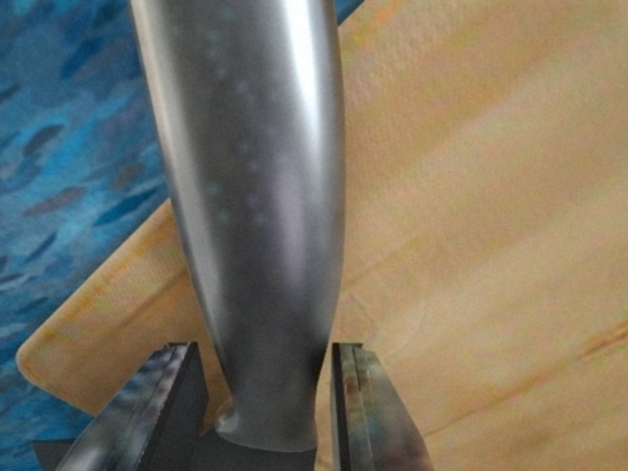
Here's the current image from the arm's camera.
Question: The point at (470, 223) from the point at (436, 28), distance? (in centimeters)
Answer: 5.2cm

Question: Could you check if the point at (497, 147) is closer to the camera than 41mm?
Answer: no

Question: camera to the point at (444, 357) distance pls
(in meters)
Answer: 0.126m

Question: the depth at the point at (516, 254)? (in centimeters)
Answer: 10.6cm

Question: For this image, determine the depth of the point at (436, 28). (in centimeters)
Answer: 7.8cm

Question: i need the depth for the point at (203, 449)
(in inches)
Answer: 3.7in

